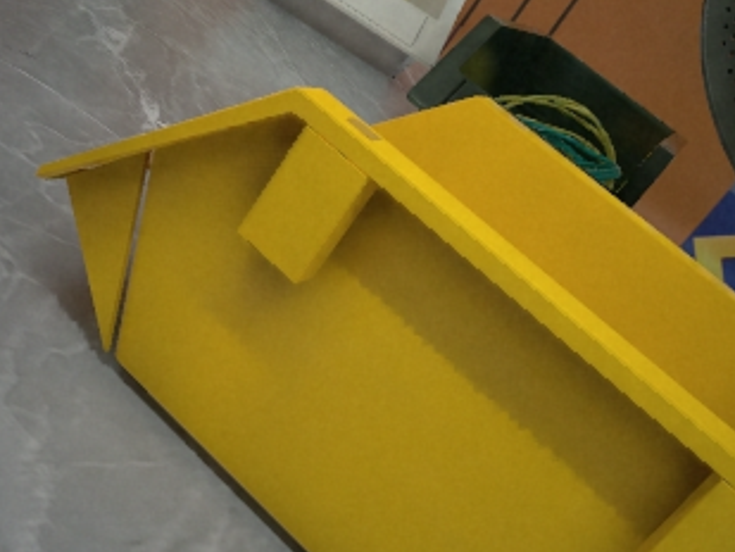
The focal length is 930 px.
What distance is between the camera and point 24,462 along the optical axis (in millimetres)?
176

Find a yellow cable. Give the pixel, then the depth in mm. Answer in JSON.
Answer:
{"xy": [605, 141], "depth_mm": 535}

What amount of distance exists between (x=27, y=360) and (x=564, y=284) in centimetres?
14.5

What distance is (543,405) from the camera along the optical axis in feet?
0.548

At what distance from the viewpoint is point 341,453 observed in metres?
0.187

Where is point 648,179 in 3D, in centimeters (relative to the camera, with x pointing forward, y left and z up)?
(45.1, -13.8, 4.7)

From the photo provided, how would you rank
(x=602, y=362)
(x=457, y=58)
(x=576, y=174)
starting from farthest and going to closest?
(x=457, y=58)
(x=576, y=174)
(x=602, y=362)

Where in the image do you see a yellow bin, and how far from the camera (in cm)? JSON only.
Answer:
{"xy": [393, 417], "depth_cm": 18.0}

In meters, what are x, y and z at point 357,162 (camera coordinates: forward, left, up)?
(0.164, 0.002, 0.020)

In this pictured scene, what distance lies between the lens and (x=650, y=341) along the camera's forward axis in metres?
0.257

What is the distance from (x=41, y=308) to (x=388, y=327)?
0.282 feet

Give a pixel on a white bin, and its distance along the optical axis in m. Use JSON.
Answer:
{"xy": [355, 27], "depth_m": 0.576}

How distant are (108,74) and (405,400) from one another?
0.699 feet

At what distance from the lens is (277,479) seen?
195 mm

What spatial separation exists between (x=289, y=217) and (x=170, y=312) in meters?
0.042

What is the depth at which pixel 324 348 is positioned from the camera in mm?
184

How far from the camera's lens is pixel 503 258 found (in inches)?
6.16

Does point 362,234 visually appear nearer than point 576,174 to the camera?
Yes

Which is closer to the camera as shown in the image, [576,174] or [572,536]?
[572,536]

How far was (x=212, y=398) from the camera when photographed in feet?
0.649
